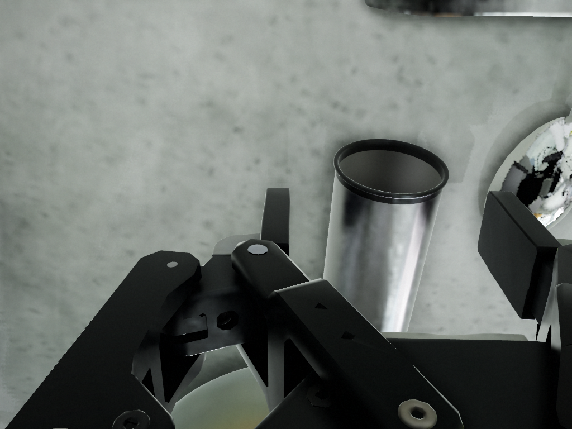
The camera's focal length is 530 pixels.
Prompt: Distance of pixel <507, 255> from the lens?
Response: approximately 0.146 meters

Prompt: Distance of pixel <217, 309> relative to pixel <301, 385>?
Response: approximately 0.035 meters

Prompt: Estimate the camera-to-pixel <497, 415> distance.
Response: approximately 0.081 meters

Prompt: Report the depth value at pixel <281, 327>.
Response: approximately 0.097 meters

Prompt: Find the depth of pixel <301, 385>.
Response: approximately 0.087 meters

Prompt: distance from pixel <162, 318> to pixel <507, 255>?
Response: approximately 0.096 meters

